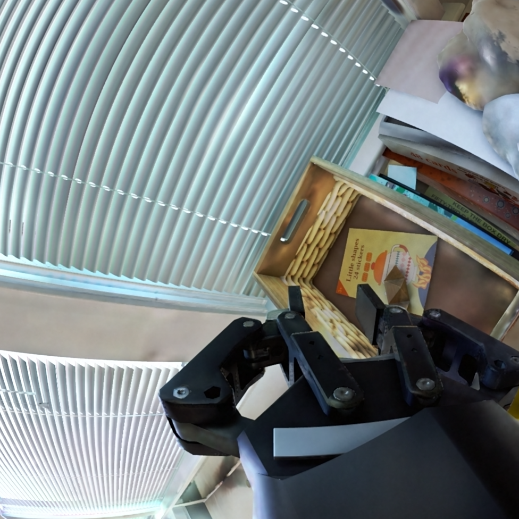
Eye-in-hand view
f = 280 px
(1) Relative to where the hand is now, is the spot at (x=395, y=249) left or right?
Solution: right
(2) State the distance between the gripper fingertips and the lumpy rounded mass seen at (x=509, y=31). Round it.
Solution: 0.32 m
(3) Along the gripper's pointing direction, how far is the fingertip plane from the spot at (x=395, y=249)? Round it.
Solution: 0.20 m
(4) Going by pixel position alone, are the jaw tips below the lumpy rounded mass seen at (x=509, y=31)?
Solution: yes
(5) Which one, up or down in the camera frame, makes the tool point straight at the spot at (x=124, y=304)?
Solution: down
